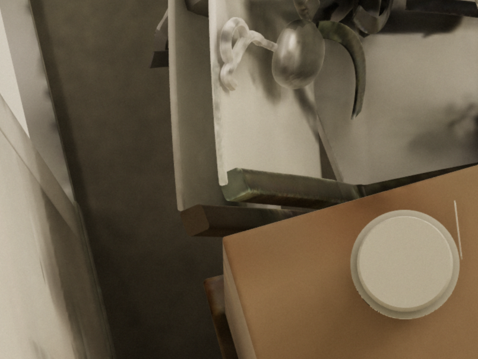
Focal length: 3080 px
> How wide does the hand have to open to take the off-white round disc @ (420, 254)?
0.08 meters
